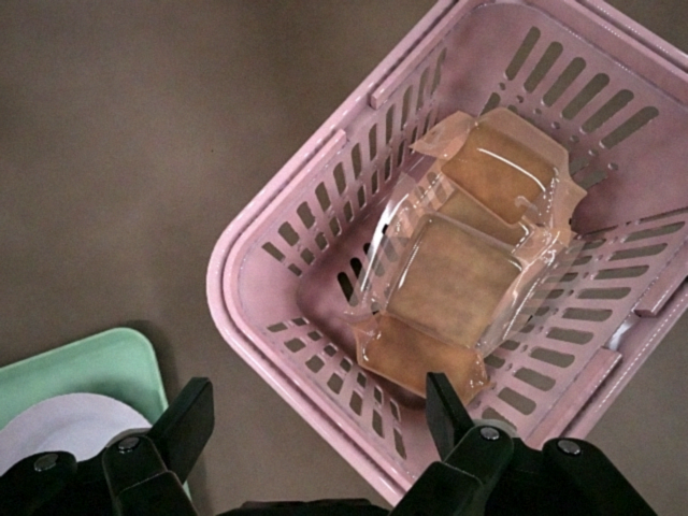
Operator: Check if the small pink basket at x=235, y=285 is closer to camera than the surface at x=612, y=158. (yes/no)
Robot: Yes
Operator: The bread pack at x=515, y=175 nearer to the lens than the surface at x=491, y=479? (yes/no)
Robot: No
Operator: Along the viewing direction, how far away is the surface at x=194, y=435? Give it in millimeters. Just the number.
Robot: 127
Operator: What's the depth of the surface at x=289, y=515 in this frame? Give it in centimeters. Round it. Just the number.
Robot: 8
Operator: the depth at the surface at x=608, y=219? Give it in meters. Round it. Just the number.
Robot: 0.29
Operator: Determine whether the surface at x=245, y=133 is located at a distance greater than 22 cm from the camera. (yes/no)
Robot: Yes
